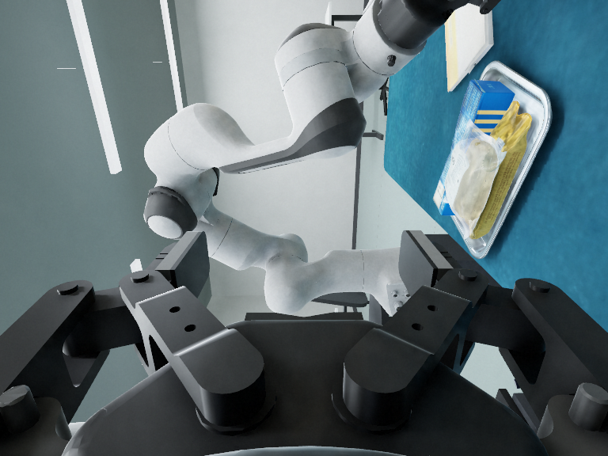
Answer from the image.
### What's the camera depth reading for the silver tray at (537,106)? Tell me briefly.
Approximately 16.4 inches.

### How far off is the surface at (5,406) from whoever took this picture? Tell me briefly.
2.5 inches.

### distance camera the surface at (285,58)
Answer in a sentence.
Its depth is about 18.0 inches.

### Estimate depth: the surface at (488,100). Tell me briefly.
18.3 inches from the camera.

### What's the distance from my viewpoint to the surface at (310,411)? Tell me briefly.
Depth: 2.4 inches.

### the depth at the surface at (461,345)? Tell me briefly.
3.5 inches or so.

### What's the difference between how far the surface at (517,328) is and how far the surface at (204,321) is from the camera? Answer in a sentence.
It's 0.9 inches farther away.

